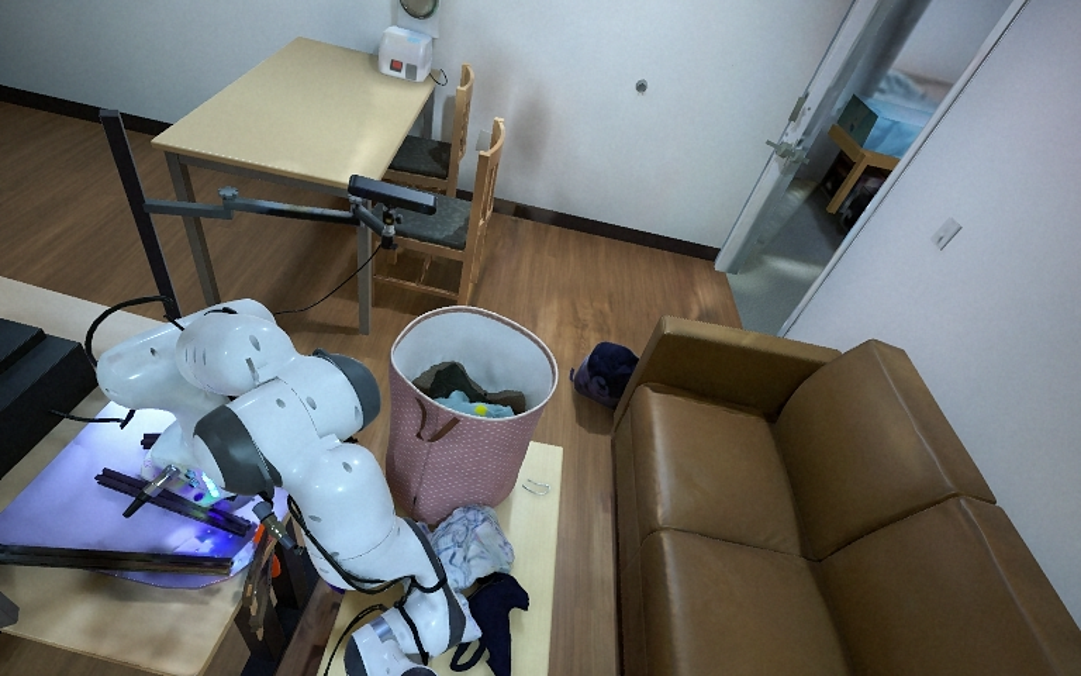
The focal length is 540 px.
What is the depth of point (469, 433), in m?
1.167
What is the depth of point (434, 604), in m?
0.794
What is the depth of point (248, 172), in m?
1.941
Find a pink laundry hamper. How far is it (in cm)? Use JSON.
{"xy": [470, 468], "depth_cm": 125.5}
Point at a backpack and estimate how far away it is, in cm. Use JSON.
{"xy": [608, 369], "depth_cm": 214.7}
